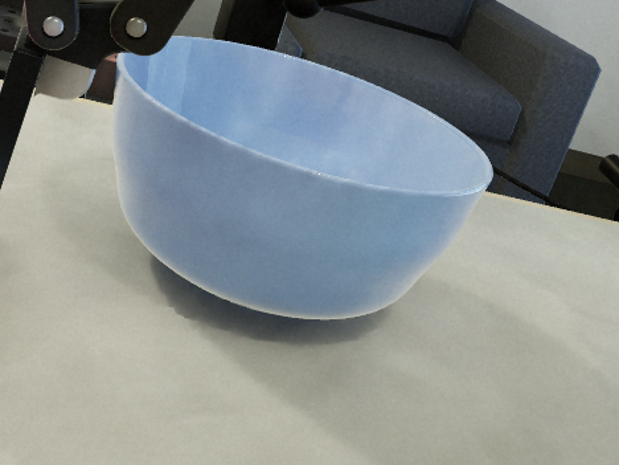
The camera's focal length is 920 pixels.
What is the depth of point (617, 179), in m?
0.82
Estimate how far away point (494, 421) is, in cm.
32.3
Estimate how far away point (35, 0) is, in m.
0.21
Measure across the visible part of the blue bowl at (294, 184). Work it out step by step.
Real size ≈ 12.6 cm
Edges: (111, 128), (452, 242)
Apparent size = √((452 − 111)² + (242 − 128)²) = 360 px
